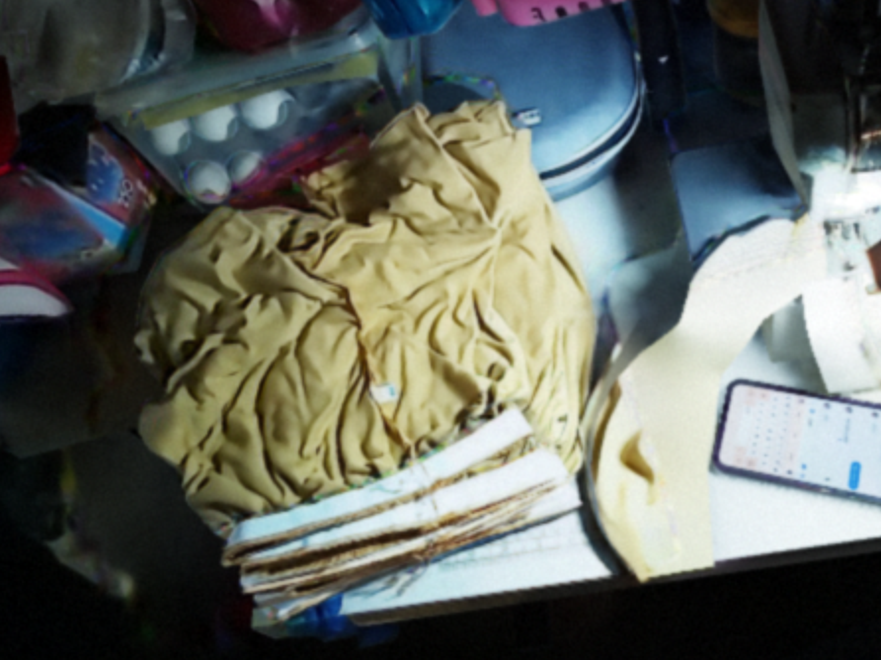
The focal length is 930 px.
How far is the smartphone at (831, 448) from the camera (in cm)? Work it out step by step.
Physical size ~ 7.9 cm
Edge pixels: (822, 495), (842, 397)
Size in pixels = sqrt((842 - 822)**2 + (495 - 397)**2) = 100 px
Depth = focal length * physical size / size in pixels = 930 * 7.9 / 100 = 73.5 cm
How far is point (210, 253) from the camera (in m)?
0.827
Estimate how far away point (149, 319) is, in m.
0.819
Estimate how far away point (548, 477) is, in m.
0.676
